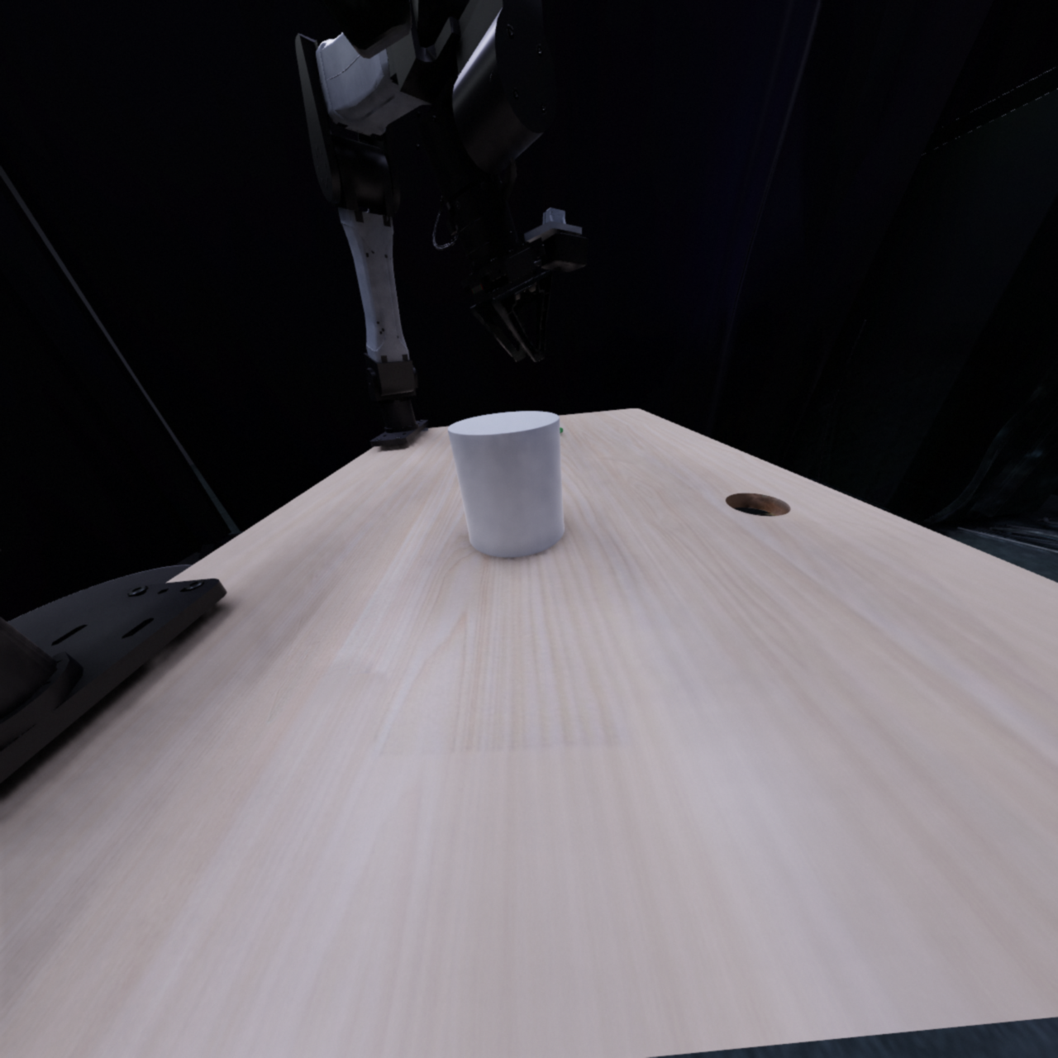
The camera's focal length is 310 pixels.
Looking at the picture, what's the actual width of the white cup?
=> 7.8 cm.
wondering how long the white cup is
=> 11.6 cm.
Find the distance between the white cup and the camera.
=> 20.7 cm.
